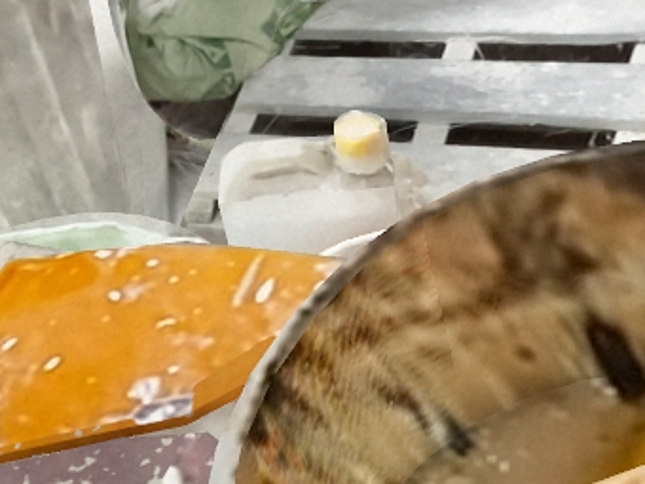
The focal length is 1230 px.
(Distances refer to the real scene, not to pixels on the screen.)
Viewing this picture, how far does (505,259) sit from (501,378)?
0.110 ft

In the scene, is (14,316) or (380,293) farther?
(14,316)

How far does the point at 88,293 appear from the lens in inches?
15.50

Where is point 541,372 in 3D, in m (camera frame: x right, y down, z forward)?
(0.054, 0.033, 0.315)

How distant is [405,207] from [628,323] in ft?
3.52

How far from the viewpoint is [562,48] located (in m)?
1.55

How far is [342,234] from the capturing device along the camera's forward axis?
4.118 feet

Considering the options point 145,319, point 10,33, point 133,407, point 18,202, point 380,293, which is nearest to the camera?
point 380,293

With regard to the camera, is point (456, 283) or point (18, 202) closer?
point (456, 283)

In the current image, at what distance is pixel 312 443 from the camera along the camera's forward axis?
0.27 metres

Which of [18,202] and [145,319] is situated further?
[18,202]

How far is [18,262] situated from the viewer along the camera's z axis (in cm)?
41.1

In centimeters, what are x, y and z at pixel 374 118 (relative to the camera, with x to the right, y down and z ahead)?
(5.2, -12.4, 125.0)

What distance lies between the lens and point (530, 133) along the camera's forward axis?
143.9cm

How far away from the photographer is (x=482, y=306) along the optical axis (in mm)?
300

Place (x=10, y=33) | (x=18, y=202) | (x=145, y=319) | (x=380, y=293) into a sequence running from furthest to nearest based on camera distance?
1. (x=18, y=202)
2. (x=10, y=33)
3. (x=145, y=319)
4. (x=380, y=293)

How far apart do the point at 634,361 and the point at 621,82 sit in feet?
3.98

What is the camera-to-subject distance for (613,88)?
1.48 meters

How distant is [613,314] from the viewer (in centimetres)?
31.0

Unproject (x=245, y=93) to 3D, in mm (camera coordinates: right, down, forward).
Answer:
(-99, -191, 1590)

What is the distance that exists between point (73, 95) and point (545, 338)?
1130mm

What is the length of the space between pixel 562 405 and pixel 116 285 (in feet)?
0.50

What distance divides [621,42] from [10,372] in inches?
50.47
